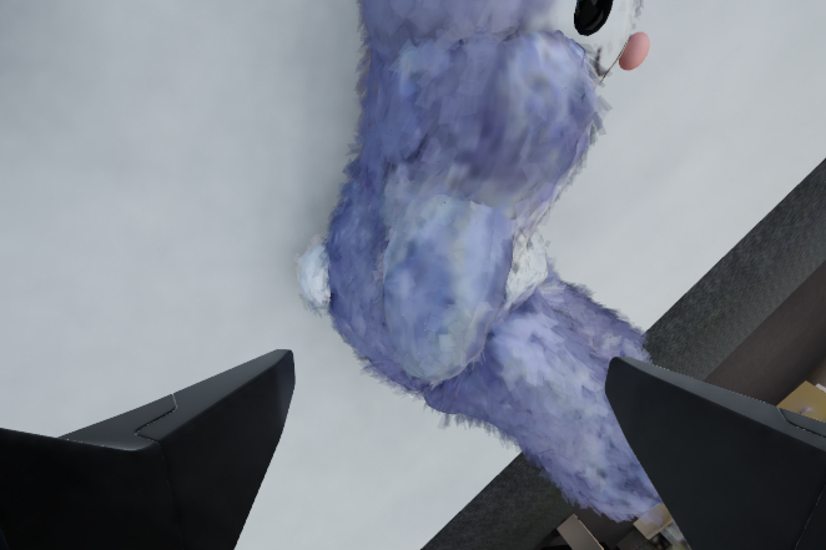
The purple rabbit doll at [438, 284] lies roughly three centimetres from the fingertips.
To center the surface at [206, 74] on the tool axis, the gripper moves nine centimetres left and eight centimetres up.
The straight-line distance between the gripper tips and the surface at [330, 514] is thirty-six centimetres.
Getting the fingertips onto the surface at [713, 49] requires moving twenty centimetres right, twelve centimetres up and twenty-four centimetres forward.
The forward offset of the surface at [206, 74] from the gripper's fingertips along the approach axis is nine centimetres.
